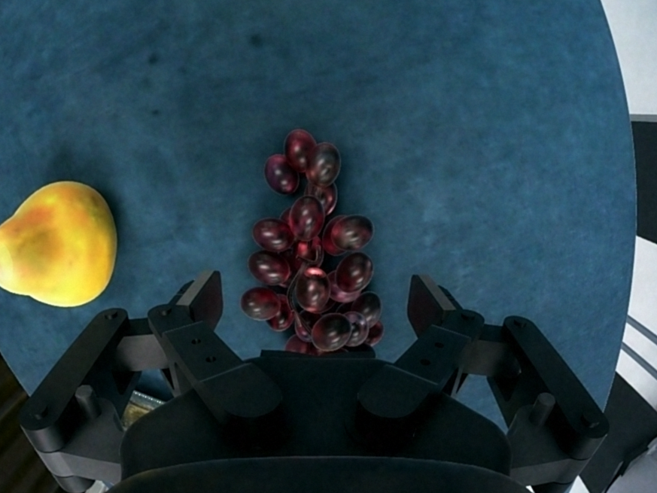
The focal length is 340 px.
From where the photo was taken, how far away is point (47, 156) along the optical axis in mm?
169

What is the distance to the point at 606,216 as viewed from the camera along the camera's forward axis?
0.195m

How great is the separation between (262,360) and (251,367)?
16mm

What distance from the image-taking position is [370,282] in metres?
0.203

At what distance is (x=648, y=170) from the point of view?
0.257 metres

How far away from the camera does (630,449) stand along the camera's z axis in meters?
0.330

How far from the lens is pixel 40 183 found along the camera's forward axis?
0.174 meters

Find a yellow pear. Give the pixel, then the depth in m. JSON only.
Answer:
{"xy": [63, 229], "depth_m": 0.131}

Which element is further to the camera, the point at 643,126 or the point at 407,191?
the point at 643,126

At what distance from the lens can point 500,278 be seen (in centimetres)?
20.5

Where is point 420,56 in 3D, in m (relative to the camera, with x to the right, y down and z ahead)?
(0.052, -0.106, 0.164)

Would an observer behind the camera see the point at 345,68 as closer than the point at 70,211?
No

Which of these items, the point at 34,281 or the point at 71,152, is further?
the point at 71,152

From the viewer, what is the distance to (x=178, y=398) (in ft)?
0.216

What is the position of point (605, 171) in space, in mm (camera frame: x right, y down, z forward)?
(203, -54, 185)

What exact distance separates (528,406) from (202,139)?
190 millimetres

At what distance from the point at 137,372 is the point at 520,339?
126 millimetres

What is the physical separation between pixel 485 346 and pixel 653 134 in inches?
14.42
